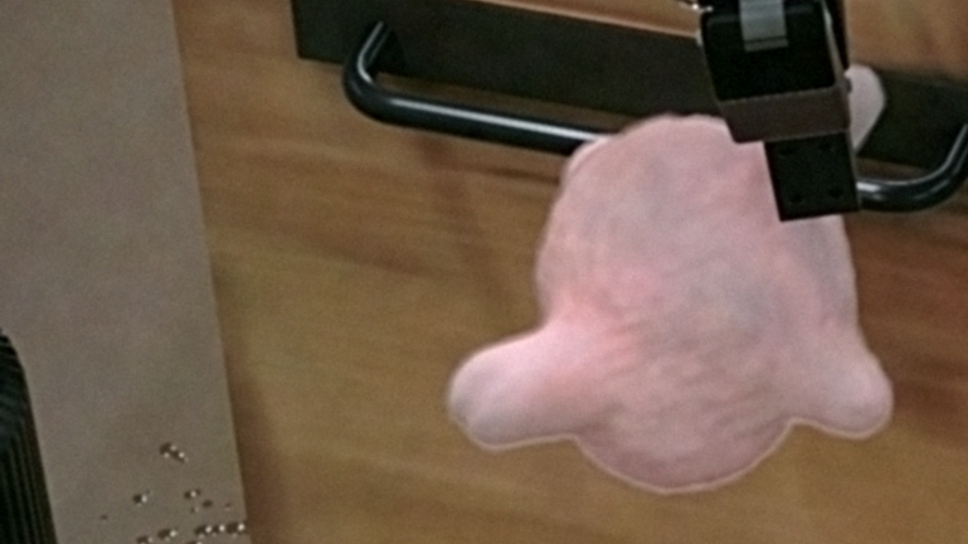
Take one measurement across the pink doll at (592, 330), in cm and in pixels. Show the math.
True span: about 9.9 cm
Endpoints: (451, 374), (851, 251)
Apparent span = sqrt((851 - 451)^2 + (374 - 251)^2) = 418 px
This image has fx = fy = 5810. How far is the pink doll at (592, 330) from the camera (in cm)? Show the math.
Depth = focal length * true span / apparent span = 5810 * 9.9 / 418 = 137.6 cm
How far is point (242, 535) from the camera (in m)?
1.753
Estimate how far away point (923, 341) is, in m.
1.547
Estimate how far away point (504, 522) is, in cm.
165.1
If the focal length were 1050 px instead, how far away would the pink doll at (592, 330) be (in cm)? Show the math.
Depth = focal length * true span / apparent span = 1050 * 9.9 / 418 = 24.9 cm
